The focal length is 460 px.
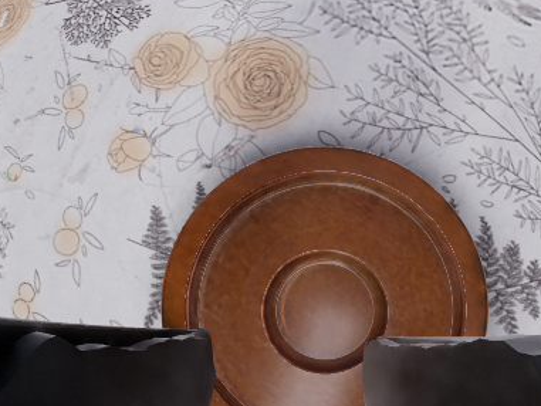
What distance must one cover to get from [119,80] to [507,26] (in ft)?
0.537

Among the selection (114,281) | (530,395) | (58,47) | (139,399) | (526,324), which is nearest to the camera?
(530,395)

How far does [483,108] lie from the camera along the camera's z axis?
0.160m

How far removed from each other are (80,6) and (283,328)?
17.0cm

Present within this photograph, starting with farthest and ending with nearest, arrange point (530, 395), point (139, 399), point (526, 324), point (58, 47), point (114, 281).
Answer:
point (58, 47) > point (114, 281) > point (526, 324) > point (139, 399) > point (530, 395)

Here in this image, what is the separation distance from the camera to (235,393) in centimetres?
14.7

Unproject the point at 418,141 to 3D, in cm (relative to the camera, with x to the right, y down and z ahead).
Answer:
(5.4, -2.3, 16.2)

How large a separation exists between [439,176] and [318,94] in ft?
0.179

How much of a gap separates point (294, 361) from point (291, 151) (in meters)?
0.070

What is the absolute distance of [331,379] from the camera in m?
0.144

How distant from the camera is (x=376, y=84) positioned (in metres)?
0.167

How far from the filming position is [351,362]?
14.5 cm

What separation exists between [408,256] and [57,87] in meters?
0.161

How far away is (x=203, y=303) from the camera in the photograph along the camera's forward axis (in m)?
0.153

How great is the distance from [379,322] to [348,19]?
0.117 metres

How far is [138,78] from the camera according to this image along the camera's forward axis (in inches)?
7.12

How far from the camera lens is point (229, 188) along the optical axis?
0.153 m

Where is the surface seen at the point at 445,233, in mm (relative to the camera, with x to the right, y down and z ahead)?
(57, 10, 142)

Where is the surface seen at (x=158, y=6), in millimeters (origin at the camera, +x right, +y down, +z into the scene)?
(-51, -85, 186)

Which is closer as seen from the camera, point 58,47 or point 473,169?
point 473,169

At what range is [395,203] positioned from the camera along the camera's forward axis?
14.9cm

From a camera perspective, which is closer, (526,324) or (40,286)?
(526,324)
